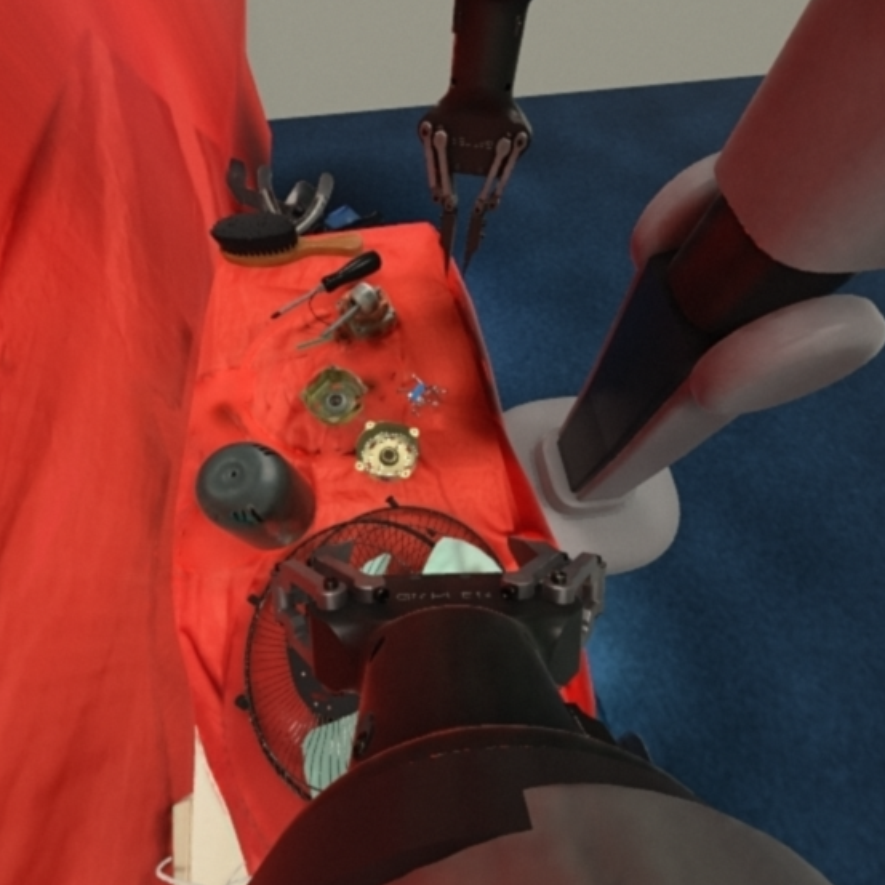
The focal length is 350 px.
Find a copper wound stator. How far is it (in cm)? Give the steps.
Position in the image: (376, 319)
Opposite edges: (355, 335), (390, 305)
Span in the image = sqrt((390 - 355)^2 + (335 - 305)^2) = 46 px
True span: about 7.0 cm
Depth = focal length * true span / span in the image = 350 * 7.0 / 46 = 53.3 cm
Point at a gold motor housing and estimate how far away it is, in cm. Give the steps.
Position in the image: (317, 392)
Opposite edges: (313, 417), (356, 374)
Span in the image = sqrt((356 - 313)^2 + (417 - 374)^2) = 61 px
True span: about 8.8 cm
Depth = focal length * true span / span in the image = 350 * 8.8 / 61 = 50.5 cm
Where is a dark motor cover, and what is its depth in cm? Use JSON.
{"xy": [258, 508], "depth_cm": 34.7}
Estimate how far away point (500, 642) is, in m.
0.076
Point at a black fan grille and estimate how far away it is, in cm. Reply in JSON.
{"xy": [301, 666], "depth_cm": 32.9}
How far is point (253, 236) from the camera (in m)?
0.550
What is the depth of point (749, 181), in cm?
29.9
